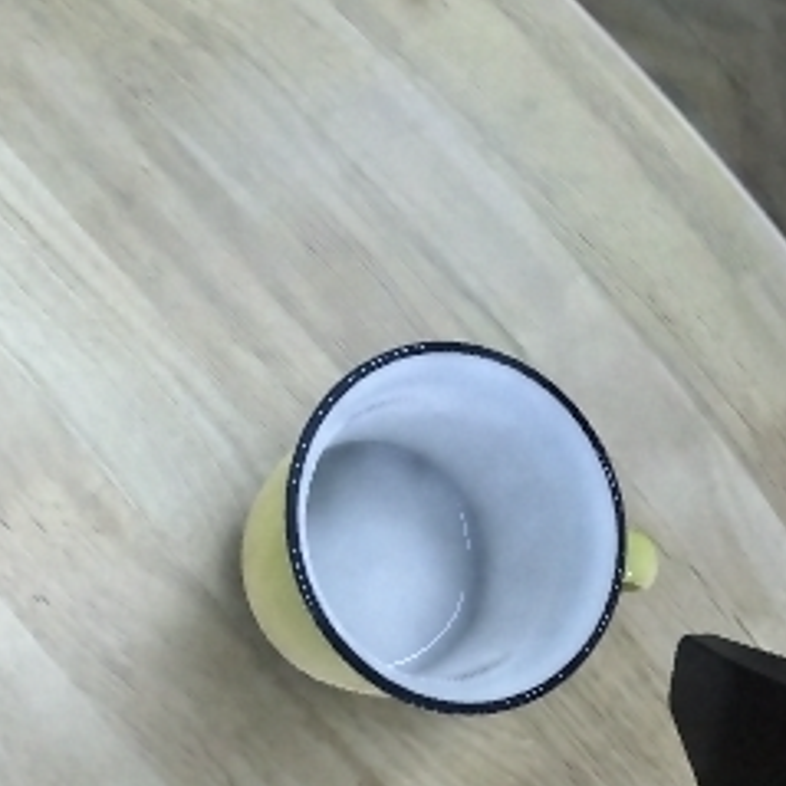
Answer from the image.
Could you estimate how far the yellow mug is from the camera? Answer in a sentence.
Looking through the camera, the yellow mug is about 12.0 inches away.
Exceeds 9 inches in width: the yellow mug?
No
